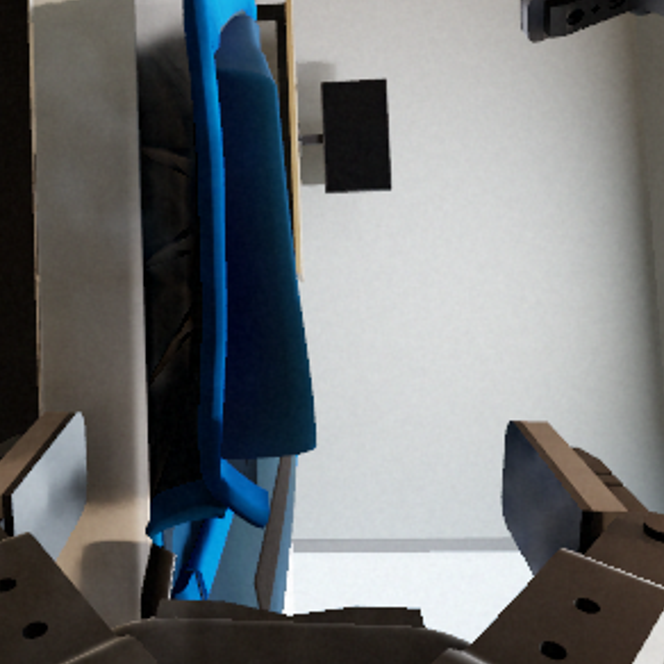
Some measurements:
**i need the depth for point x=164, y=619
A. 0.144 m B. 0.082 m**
B

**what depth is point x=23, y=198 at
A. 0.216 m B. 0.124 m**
A

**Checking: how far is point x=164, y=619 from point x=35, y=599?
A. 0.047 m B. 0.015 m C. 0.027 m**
B

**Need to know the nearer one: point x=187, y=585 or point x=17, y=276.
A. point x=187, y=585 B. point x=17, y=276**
A

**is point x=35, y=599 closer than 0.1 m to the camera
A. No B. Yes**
B

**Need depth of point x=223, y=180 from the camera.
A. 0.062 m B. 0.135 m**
B

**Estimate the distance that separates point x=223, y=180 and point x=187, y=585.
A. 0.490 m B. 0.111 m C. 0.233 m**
B

